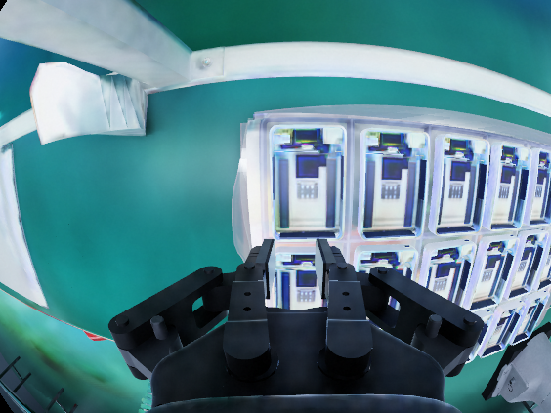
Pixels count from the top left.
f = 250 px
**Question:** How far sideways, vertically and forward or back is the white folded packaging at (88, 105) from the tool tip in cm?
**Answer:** Shift 20.3 cm left, 12.2 cm up and 4.7 cm forward.

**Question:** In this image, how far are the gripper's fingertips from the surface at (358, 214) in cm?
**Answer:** It's 11.5 cm.

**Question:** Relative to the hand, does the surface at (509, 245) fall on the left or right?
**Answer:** Pretty sure it's right.

